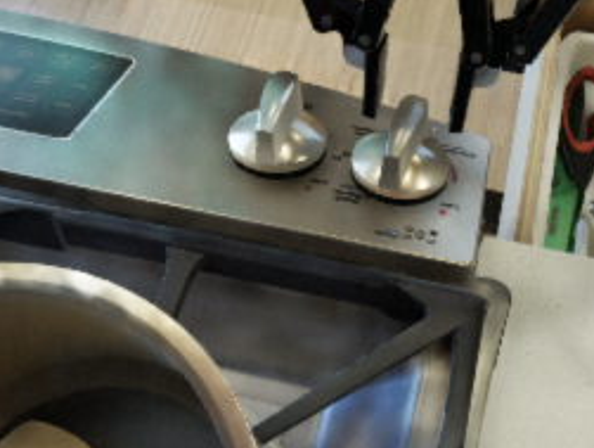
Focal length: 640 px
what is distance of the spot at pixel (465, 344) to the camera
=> 11.1 inches.
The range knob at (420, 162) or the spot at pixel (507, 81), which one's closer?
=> The range knob at (420, 162).
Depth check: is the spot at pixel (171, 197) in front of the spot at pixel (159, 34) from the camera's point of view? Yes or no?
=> Yes.
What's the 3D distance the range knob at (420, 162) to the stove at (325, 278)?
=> 3.2 inches.
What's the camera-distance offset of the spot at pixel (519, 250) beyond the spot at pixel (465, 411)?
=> 2.6 inches.
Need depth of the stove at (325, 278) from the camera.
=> 11.8 inches.
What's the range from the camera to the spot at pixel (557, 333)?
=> 12.4 inches.
